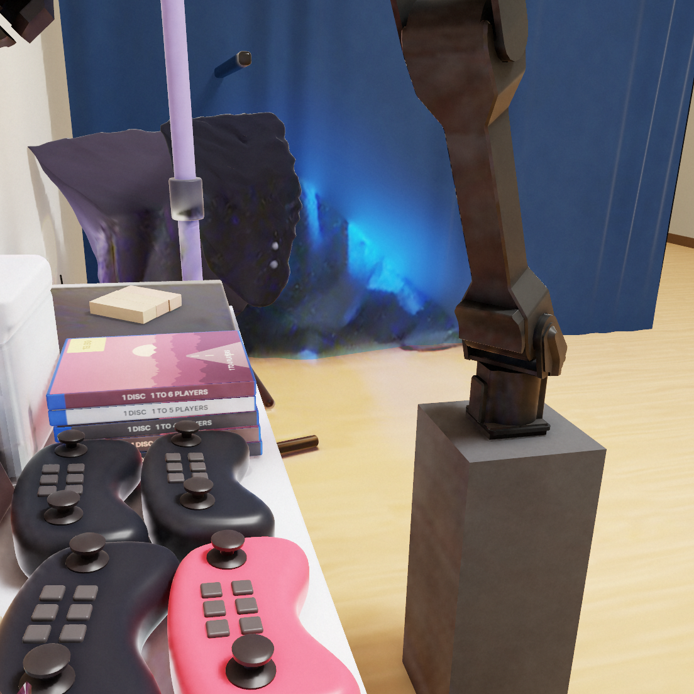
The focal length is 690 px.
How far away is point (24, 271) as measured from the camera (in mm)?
582

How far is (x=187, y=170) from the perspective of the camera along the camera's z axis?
1.085 m

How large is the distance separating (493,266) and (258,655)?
15.08 inches

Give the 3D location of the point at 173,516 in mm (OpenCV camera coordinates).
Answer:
(-114, 112, 452)

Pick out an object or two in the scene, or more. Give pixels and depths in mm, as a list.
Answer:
- red game controller [249, 654]: 313 mm
- game case [180, 372]: 598 mm
- purple pole [181, 185]: 1082 mm
- wooden block [133, 315]: 790 mm

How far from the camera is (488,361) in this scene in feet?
2.189

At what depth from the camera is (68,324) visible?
30.75 inches

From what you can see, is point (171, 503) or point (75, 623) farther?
point (171, 503)

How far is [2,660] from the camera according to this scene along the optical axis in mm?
324

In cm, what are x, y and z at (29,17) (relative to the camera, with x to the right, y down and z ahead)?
(-15.3, -15.9, 33.5)

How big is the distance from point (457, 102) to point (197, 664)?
401mm

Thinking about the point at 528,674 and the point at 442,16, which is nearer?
the point at 442,16

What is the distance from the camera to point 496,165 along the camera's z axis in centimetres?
52.8

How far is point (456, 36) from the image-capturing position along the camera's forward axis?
0.462 m

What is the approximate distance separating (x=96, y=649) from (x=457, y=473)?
384 millimetres

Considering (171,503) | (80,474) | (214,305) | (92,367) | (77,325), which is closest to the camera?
(171,503)

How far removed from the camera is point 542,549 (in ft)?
2.191

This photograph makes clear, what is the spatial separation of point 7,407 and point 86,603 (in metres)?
0.221
